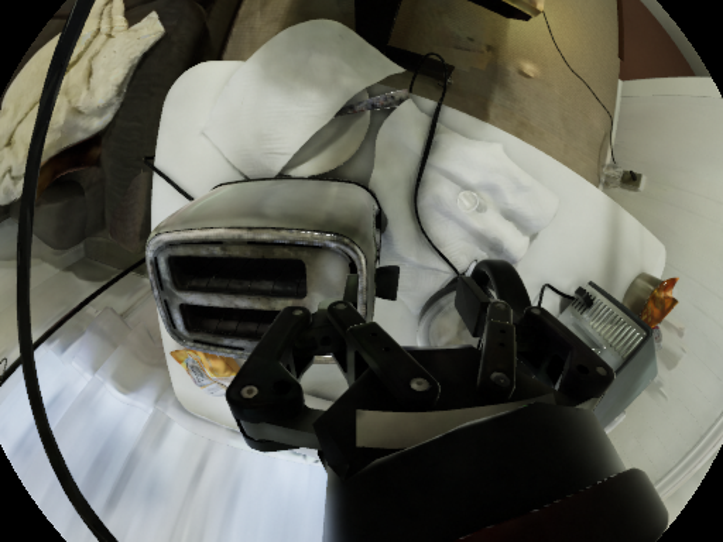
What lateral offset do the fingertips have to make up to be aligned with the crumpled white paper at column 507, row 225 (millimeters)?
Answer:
186 millimeters to the right
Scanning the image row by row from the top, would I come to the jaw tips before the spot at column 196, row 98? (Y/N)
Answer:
N
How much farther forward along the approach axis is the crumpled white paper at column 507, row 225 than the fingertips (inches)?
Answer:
8.1 inches
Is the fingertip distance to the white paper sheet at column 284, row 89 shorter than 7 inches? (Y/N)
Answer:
N
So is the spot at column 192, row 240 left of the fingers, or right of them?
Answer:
left
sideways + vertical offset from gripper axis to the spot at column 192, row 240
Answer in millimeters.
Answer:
169 millimeters to the left, 22 millimeters up
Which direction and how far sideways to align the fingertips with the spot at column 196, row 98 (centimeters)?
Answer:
27.2 centimeters to the left
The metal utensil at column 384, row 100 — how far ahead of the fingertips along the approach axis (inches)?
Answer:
8.0 inches
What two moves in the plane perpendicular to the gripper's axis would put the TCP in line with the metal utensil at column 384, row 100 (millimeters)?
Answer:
1 millimeter to the right, 157 millimeters up
